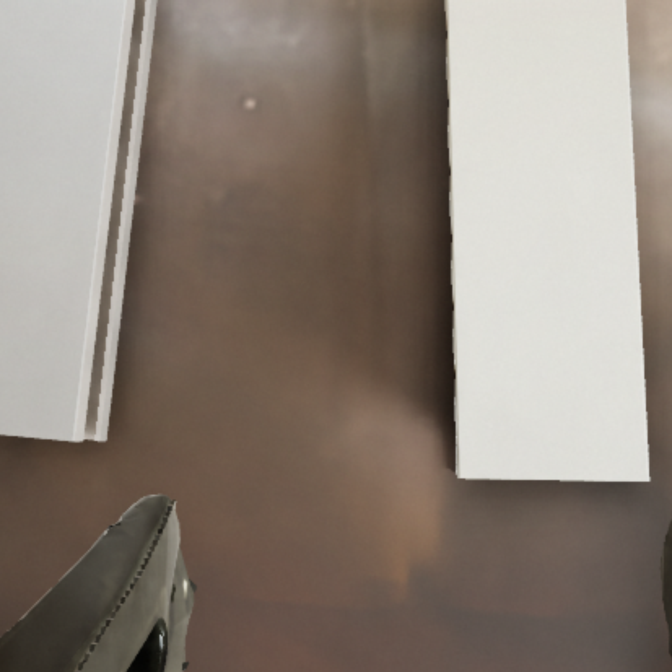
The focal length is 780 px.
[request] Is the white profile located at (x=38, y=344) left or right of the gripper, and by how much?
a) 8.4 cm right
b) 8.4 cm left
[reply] b
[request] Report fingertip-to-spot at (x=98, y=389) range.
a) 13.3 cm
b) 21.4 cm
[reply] a
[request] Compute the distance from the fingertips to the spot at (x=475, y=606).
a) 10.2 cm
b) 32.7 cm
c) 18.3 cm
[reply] a
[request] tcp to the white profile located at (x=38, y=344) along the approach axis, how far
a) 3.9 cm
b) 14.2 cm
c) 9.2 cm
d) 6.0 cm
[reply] c
